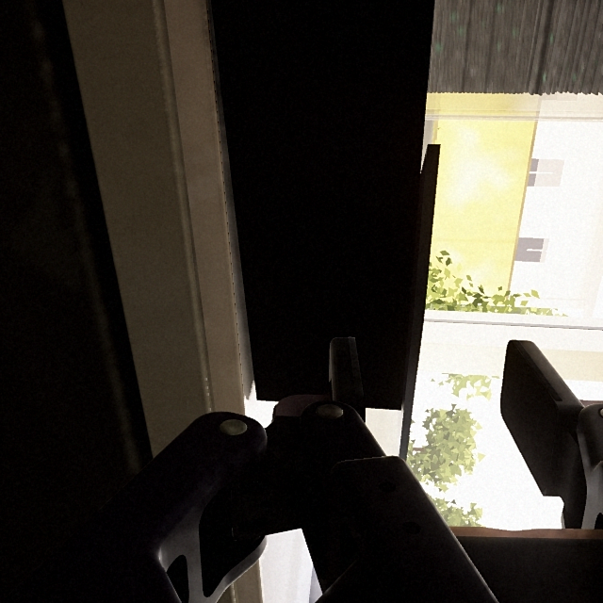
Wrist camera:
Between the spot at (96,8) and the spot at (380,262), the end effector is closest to the spot at (380,262).
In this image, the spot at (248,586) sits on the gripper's left.
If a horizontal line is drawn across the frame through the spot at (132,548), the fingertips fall above it.
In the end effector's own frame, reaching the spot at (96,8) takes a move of 9 cm to the left, 9 cm up and 3 cm forward.
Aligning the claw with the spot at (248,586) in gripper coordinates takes 6 cm to the left and 16 cm down.
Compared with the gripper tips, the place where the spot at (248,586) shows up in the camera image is lower.
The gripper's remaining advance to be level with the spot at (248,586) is 9 cm.
